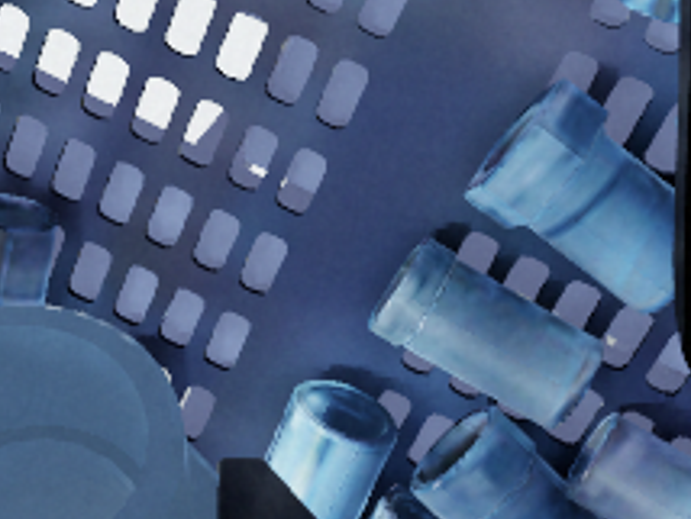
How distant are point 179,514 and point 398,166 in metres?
0.310

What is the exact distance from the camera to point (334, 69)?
400 millimetres

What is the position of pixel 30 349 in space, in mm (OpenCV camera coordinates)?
(-24, 7, 107)

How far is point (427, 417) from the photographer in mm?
432

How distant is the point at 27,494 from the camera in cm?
12.7

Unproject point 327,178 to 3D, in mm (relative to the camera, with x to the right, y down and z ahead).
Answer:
(-5, -23, 411)

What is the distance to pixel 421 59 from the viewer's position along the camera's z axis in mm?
394

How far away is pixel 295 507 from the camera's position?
0.358 ft

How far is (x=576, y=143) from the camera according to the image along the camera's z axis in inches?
14.26

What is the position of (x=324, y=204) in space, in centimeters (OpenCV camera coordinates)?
(-0.6, -1.6, 41.4)

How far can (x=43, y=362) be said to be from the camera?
0.356 feet

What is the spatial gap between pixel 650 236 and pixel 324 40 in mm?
103

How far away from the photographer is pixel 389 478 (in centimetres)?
44.2

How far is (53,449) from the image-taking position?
0.116 meters

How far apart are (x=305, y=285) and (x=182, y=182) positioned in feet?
0.156
